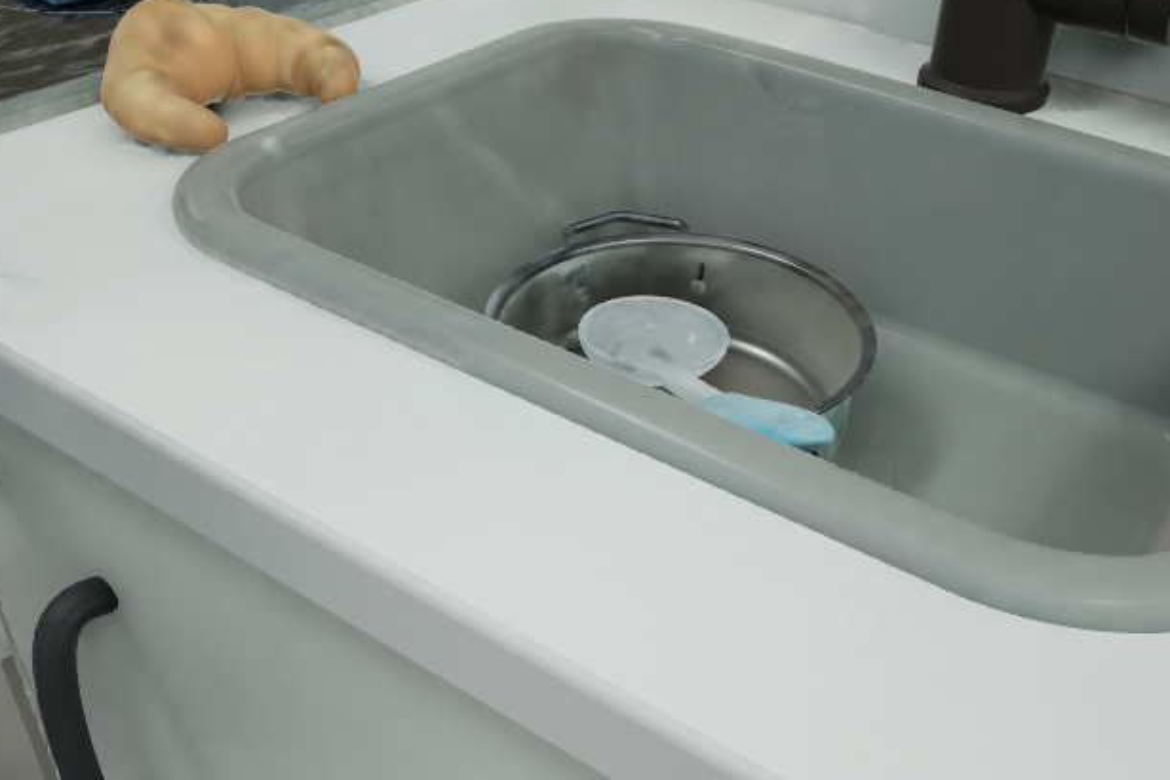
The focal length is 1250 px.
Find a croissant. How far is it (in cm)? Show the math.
Pixel: (166, 103)
Edge pixels: (106, 62), (346, 96)
Size in pixels = sqrt((346 - 106)**2 + (96 - 62)**2) = 242 px
Real size ~ 5.7 cm
Distance from the camera = focal length * real size / size in pixels = 1250 * 5.7 / 242 = 29.4 cm
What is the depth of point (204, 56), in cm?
30.8
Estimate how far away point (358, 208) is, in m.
0.316
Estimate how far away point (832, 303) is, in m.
0.331
